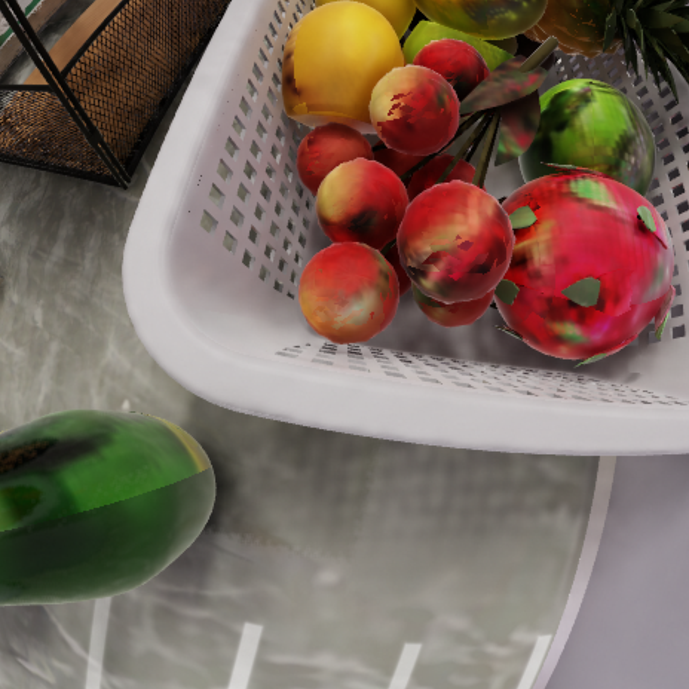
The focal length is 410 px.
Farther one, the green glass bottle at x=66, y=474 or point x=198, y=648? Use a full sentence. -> Comparing point x=198, y=648 and the green glass bottle at x=66, y=474, the more distant object is point x=198, y=648.
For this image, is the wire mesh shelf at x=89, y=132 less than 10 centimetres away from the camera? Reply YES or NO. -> NO.
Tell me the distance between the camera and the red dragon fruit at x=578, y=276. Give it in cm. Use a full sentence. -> As far as I can tell, the red dragon fruit at x=578, y=276 is 14.2 centimetres from the camera.
